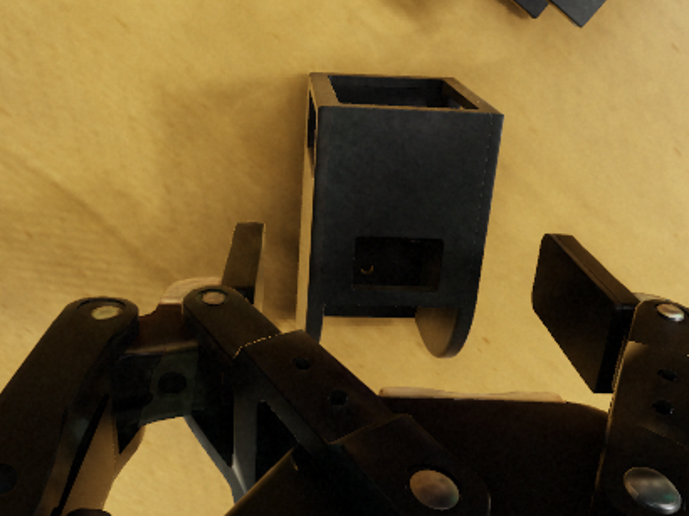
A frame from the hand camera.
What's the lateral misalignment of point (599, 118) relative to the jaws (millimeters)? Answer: Right: 67 mm.
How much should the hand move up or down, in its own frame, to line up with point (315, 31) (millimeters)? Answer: Up: 55 mm.
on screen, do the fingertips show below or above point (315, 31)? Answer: Below.
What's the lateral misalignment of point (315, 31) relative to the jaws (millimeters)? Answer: Left: 21 mm.
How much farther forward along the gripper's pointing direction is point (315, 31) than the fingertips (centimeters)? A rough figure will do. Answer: 3 cm.
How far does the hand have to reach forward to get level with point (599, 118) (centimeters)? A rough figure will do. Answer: 3 cm.
